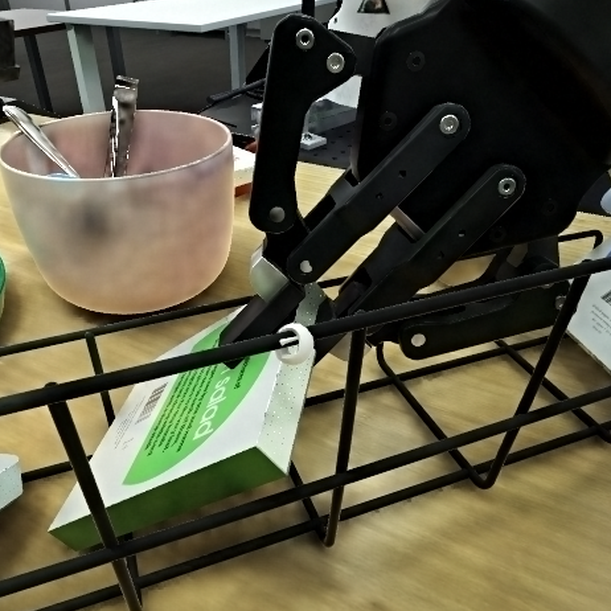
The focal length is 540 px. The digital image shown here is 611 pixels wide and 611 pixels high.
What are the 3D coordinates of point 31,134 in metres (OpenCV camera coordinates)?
(-0.157, -0.098, 0.301)

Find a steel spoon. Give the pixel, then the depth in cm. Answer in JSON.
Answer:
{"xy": [19, 118], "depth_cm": 29.9}

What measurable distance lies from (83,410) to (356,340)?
0.171 metres

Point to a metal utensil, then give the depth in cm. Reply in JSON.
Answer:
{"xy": [126, 89], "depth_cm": 33.8}

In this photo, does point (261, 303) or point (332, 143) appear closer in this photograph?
point (261, 303)

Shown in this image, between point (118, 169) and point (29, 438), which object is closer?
point (29, 438)

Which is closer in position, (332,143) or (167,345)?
(167,345)

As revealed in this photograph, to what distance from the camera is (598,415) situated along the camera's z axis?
0.828 feet

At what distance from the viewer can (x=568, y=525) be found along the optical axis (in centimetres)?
20.4

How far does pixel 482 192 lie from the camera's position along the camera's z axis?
6.27 inches

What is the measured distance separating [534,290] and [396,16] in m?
0.514

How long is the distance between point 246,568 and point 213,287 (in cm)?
18.7

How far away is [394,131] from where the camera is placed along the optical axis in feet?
0.516

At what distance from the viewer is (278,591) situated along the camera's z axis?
179 millimetres

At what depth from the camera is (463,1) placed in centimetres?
14.6

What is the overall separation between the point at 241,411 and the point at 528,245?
10.8cm

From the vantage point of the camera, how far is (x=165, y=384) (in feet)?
0.704

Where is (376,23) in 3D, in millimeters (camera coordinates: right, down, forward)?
(76, -308, 594)

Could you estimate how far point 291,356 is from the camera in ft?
0.372
